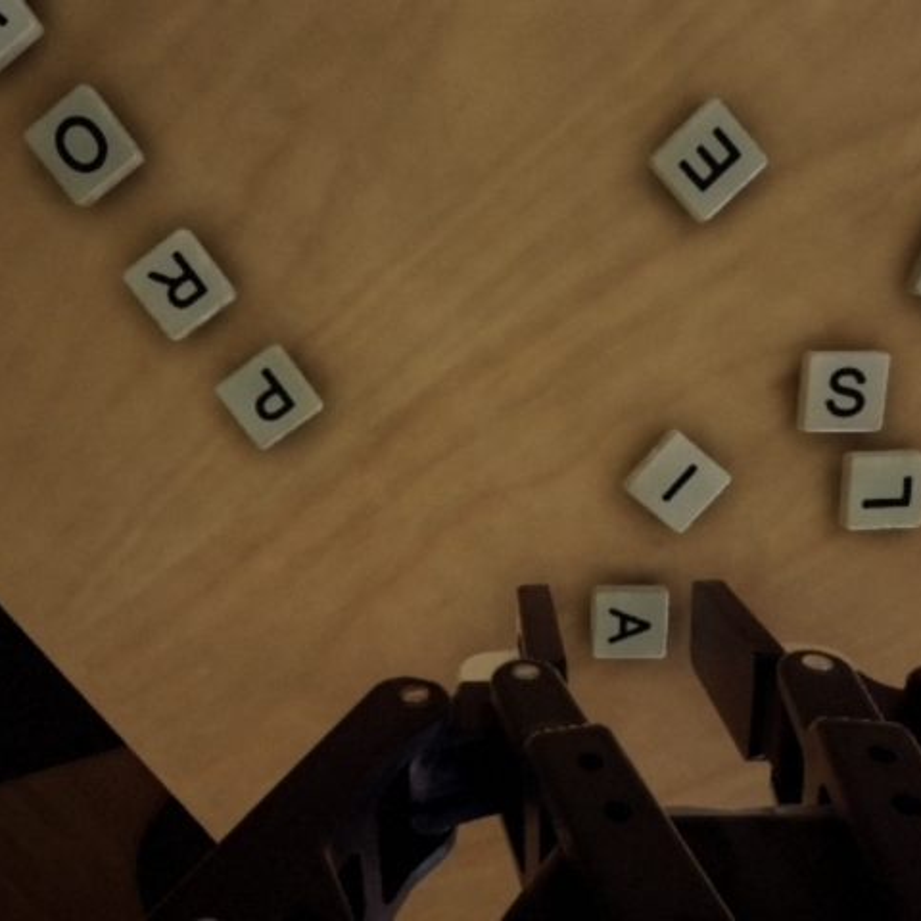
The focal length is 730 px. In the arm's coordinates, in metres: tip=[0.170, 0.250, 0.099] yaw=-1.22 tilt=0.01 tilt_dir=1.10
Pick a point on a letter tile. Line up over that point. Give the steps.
Letter tile: pixel (628, 622)
Going straight down, the gripper lands at: (608, 593)
Offset right in the picture ≈ 0.005 m
Offset up in the picture ≈ -0.008 m
Picture right, in the arm's axes = (cos(yaw), sin(yaw)) = (cos(-1.22), sin(-1.22)) = (0.344, -0.939)
Picture up, in the arm's axes = (-sin(yaw), cos(yaw)) = (0.939, 0.344)
Move = offset right · picture right + offset up · picture up = 0.005 · (0.344, -0.939) + (-0.008) · (0.939, 0.344) = (-0.006, -0.007) m
New position = tip + move = (0.170, 0.250) + (-0.006, -0.007) = (0.164, 0.243) m
Distance to move = √((-0.006)² + (-0.007)²) = 0.009 m
Lined up before the move (within 0.02 m)? 0.009 < 0.02, so yes
